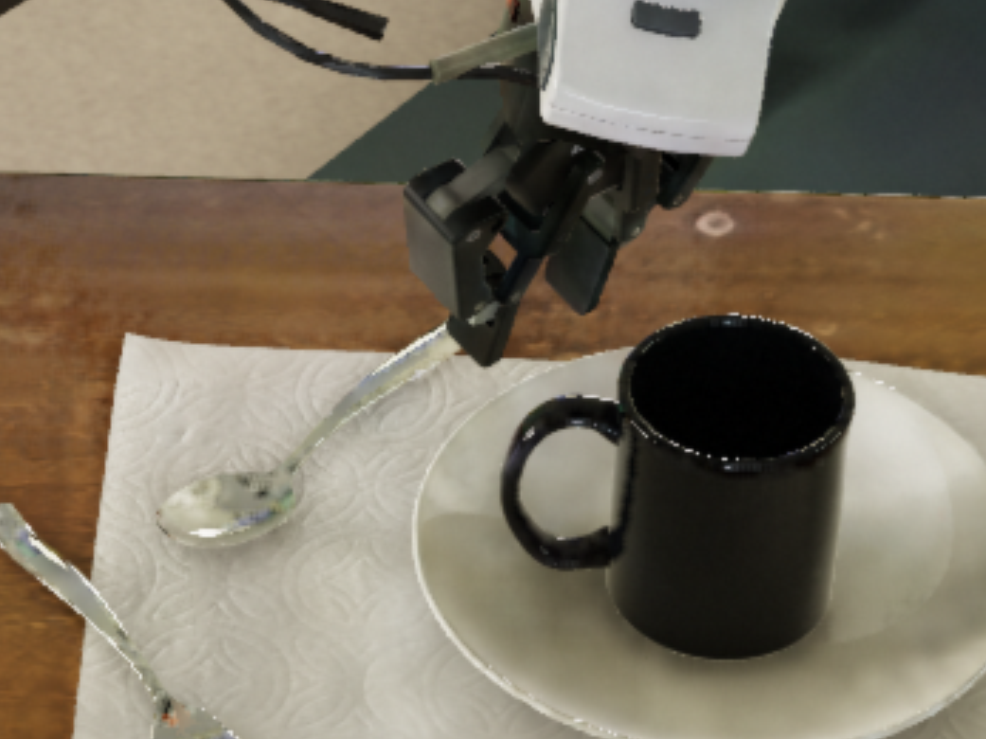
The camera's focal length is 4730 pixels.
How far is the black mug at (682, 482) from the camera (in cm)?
164.6
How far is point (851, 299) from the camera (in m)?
1.846
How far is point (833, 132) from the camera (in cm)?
323.6
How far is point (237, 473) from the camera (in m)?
1.748
